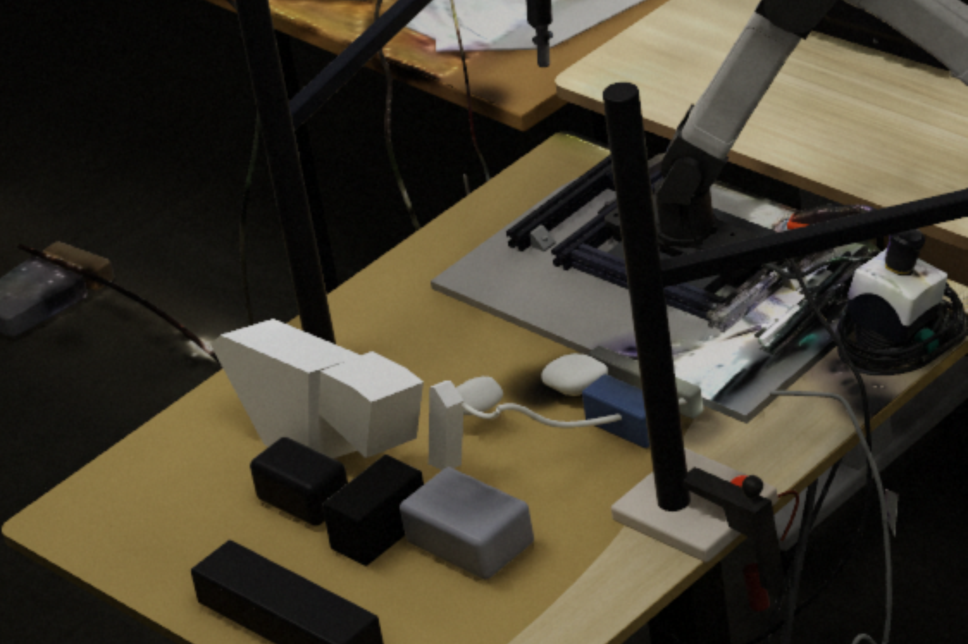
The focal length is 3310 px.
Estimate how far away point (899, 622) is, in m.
4.50
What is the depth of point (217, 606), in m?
3.39
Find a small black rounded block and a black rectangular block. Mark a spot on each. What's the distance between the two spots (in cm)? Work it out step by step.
Small black rounded block: at (279, 472), depth ≈ 348.8 cm
Black rectangular block: at (383, 486), depth ≈ 343.0 cm
Offset in the image plane ≈ 11.0 cm
Depth offset = 348.8 - 343.0 = 5.8 cm
Straight-line distance = sqrt(offset in the image plane^2 + depth offset^2) = sqrt(11.0^2 + 5.8^2) = 12.4 cm
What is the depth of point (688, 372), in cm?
359.4
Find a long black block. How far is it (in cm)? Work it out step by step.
Pixel: (309, 615)
Edge pixels: (270, 641), (304, 577)
Apparent size = sqrt((304 - 270)^2 + (641 - 577)^2) = 72 px
True size ≈ 7.3 cm
Depth = focal length * true size / apparent size = 3310 * 7.3 / 72 = 335.6 cm
